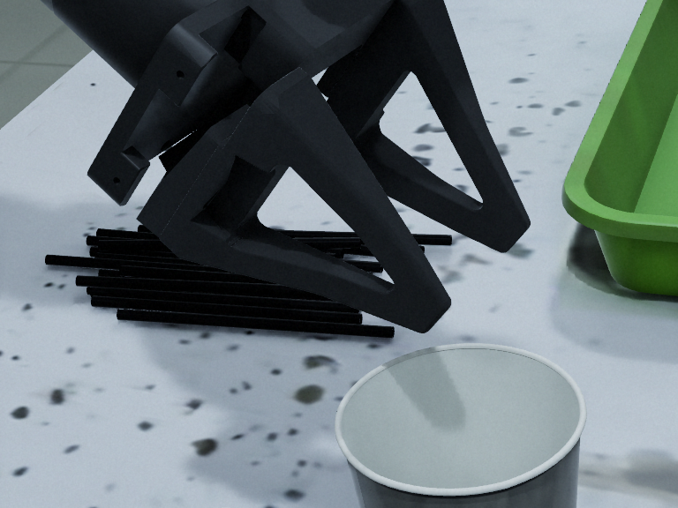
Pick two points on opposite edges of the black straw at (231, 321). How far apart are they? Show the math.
Real span ≈ 12.0 cm
Opposite edges: (116, 314), (394, 332)
Apparent span = sqrt((394 - 116)^2 + (332 - 314)^2) = 279 px
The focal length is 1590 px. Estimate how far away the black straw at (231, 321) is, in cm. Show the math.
Distance = focal length * real span / apparent span = 1590 * 12.0 / 279 = 68.4 cm
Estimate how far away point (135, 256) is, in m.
0.71
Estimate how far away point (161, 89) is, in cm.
42.5
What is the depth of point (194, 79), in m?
0.42
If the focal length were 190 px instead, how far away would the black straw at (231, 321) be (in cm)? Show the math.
Distance = focal length * real span / apparent span = 190 * 12.0 / 279 = 8.2 cm
